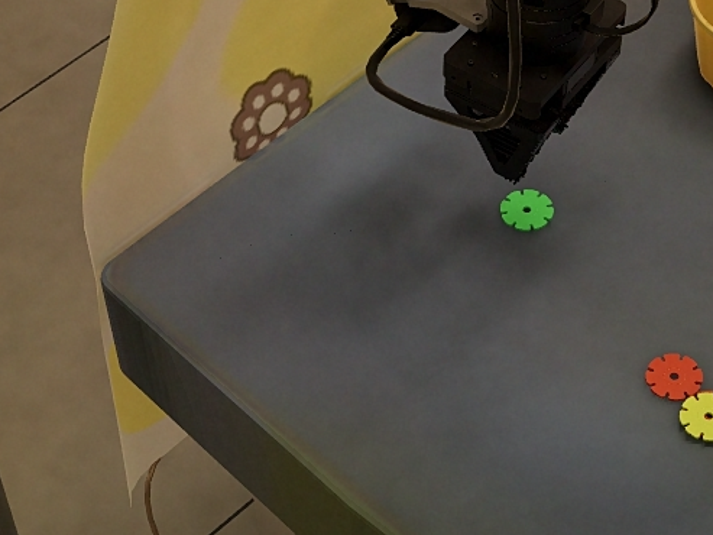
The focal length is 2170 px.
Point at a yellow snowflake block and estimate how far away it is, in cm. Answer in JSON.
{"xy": [697, 407], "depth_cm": 125.3}
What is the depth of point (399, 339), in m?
1.297
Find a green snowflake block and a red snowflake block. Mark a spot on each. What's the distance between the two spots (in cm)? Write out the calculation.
Green snowflake block: at (524, 201), depth: about 136.2 cm
Red snowflake block: at (663, 379), depth: about 127.0 cm
Difference in the image plane: about 13.1 cm
Depth difference = 136.2 - 127.0 = 9.2 cm
Distance = sqrt(difference in the image plane^2 + depth difference^2) = sqrt(13.1^2 + 9.2^2) = 16.0 cm
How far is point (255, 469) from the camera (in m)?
1.305
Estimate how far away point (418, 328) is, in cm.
130.1
